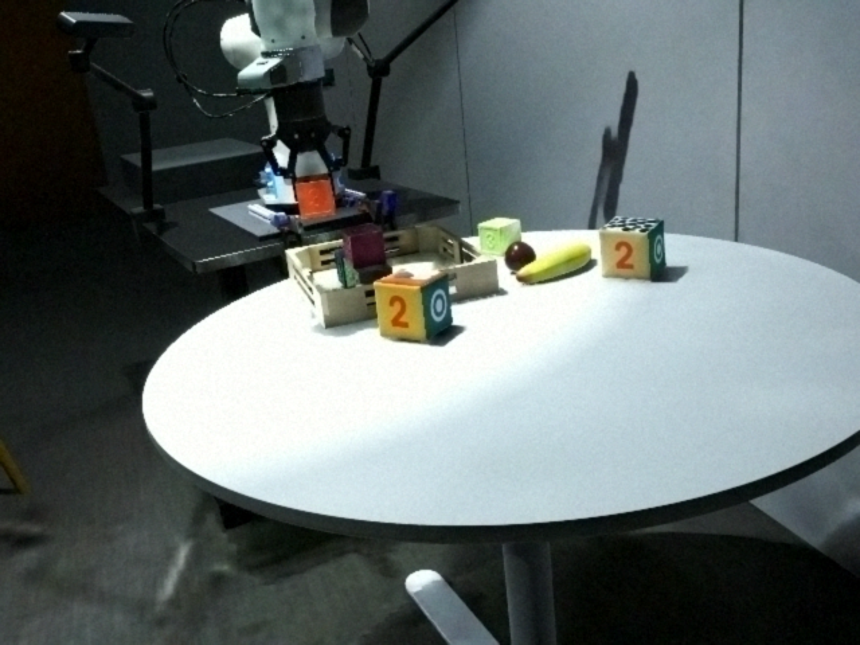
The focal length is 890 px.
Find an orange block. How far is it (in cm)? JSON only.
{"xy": [308, 187], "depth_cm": 132.7}
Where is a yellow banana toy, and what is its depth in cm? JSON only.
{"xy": [577, 260], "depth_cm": 141.9}
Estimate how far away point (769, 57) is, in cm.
170.0
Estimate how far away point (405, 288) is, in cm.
118.9
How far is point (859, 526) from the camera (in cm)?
172.5
